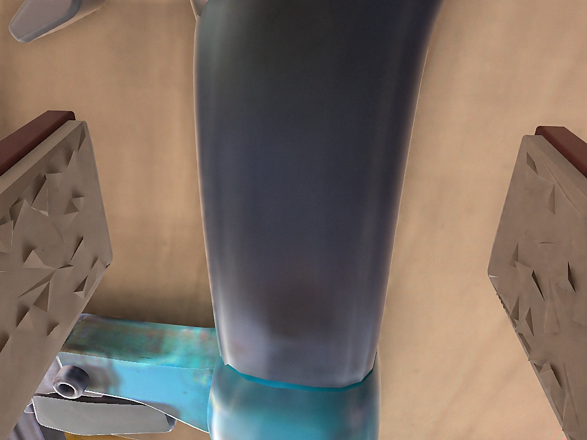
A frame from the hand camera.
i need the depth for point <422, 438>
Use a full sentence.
The range from the camera to point <422, 438> is 17.1 centimetres.
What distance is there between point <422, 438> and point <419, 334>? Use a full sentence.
Point <422, 438> and point <419, 334> are 4.7 centimetres apart.
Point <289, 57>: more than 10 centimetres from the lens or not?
nope
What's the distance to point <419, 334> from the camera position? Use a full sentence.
Looking through the camera, point <419, 334> is about 14.8 centimetres away.
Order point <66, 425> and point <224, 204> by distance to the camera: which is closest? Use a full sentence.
Comparing point <66, 425> with point <224, 204>, the nearer to the camera is point <224, 204>.
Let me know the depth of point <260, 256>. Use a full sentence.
Point <260, 256> is at a depth of 8.9 centimetres.
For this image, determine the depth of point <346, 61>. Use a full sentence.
From the viewpoint of this photo, point <346, 61> is 6.9 centimetres away.
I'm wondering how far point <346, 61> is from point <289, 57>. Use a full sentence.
The real-world distance between point <289, 57> and point <346, 61> is approximately 0.8 centimetres.
